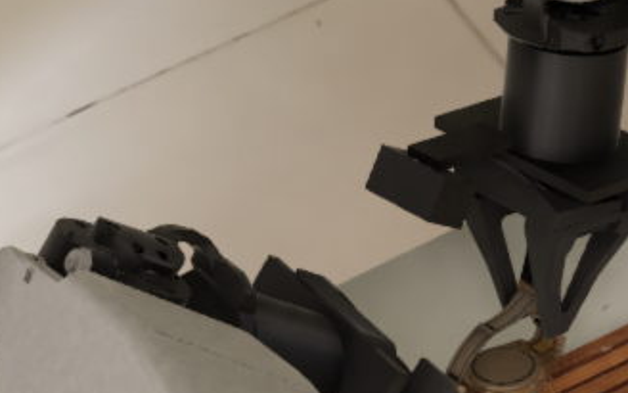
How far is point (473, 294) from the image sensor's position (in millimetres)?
1502

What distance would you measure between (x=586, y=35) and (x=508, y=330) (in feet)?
0.759

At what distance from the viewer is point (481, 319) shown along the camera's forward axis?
1.489m

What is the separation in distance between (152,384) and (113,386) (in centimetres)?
2.2

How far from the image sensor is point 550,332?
1.383 m

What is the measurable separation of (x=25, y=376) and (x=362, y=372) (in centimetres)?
17.9

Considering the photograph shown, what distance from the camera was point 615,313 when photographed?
1.472 m

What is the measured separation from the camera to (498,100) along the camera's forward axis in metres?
1.390

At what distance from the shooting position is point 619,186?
1314 millimetres

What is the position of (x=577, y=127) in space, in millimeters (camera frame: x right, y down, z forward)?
(122, -32, 1321)

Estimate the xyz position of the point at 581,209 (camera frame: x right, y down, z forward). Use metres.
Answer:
(0.124, 0.006, 1.332)

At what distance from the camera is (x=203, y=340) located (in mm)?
1068

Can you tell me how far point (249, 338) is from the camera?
1119mm

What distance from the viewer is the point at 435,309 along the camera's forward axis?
1501 millimetres

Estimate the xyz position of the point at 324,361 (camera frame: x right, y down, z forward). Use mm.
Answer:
(4, 70, 1212)
